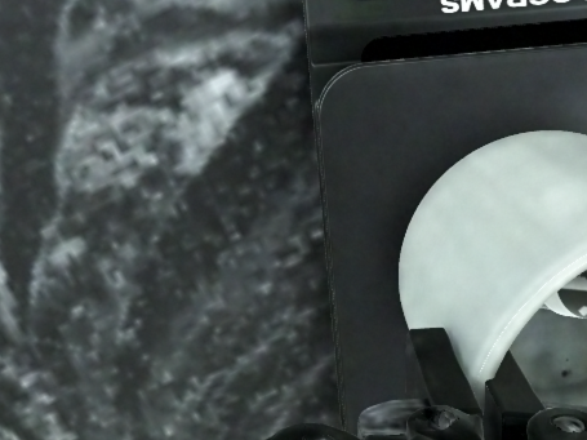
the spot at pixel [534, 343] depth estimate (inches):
9.4
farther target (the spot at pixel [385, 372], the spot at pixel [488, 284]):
spot at pixel [385, 372]
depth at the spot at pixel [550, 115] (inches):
9.5
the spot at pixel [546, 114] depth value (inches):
9.5
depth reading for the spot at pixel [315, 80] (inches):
10.0
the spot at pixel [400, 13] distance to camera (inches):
9.8
